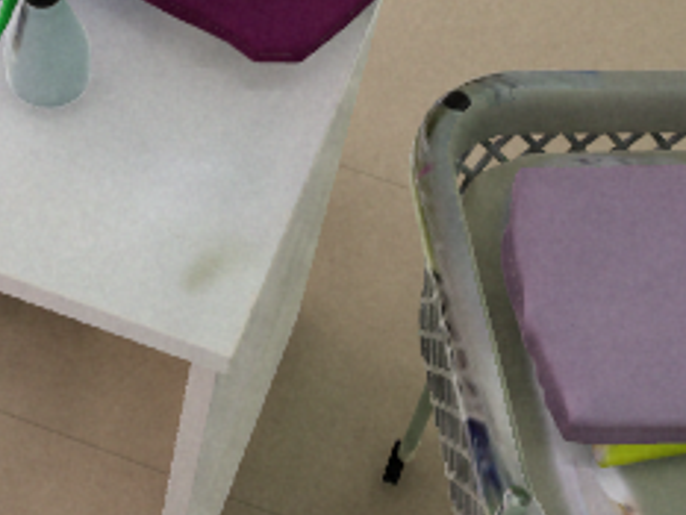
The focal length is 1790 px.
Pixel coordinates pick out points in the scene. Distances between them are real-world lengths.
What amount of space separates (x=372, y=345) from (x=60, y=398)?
0.45 meters

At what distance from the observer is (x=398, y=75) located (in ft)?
9.40

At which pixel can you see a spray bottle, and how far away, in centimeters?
[57, 72], 161.9 centimeters

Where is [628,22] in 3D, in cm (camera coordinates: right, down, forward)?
(46.5, -38.8, 301.1)

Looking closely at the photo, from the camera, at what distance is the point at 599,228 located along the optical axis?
174.6cm

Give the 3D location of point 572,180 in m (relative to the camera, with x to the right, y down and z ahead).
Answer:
(0.221, -0.075, 1.780)

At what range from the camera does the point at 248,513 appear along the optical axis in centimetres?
238.3

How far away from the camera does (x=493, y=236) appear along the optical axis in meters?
1.83

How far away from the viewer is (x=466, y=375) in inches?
65.04

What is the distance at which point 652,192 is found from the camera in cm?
178.6

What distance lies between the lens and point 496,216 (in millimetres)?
1842

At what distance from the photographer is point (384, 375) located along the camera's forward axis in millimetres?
2542
